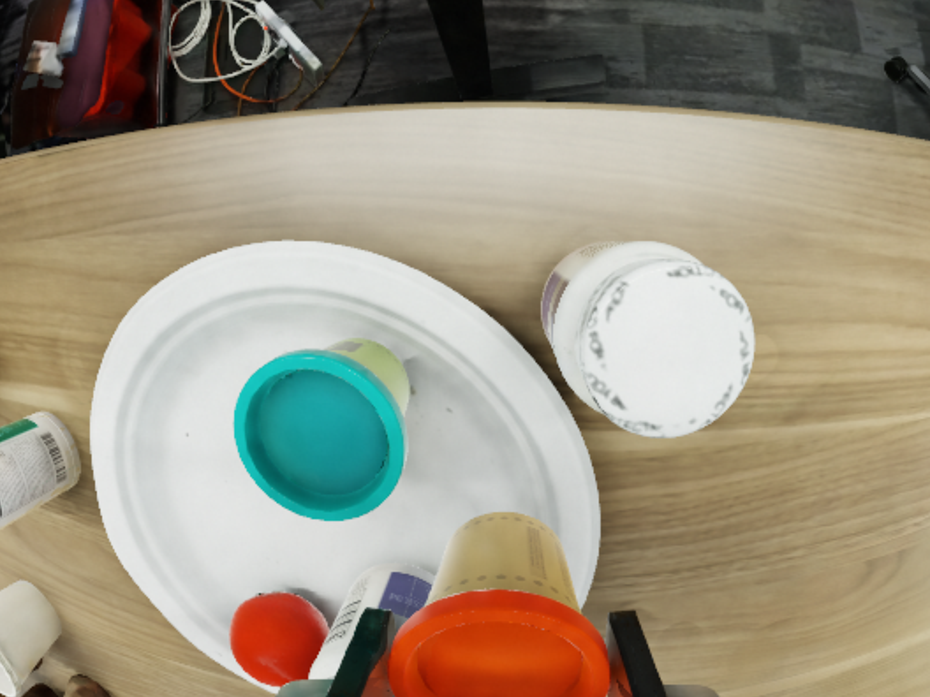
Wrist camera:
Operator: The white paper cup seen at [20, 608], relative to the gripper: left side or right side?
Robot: left
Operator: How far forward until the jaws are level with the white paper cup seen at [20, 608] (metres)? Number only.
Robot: 0.054
